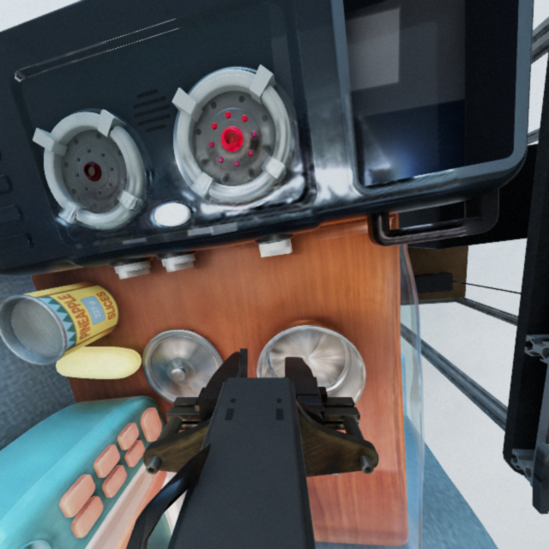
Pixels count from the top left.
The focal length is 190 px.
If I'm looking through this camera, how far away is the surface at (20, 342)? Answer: Approximately 180 millimeters.
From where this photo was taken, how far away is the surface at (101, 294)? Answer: The depth is 207 millimeters.
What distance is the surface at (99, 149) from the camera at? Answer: About 145 millimeters.
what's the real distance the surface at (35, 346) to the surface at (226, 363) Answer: The distance is about 200 millimeters.
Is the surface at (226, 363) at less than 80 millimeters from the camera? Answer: no
